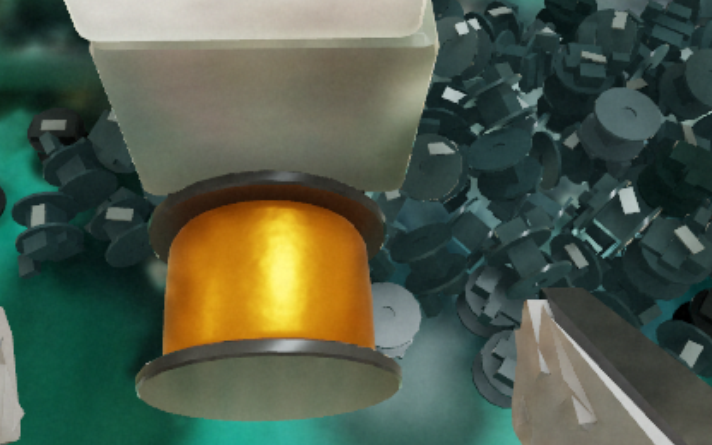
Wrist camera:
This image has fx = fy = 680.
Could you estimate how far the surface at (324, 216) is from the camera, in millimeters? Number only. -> 72
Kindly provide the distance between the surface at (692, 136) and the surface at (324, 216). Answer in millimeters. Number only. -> 332
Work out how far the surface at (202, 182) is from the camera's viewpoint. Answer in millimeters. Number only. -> 69
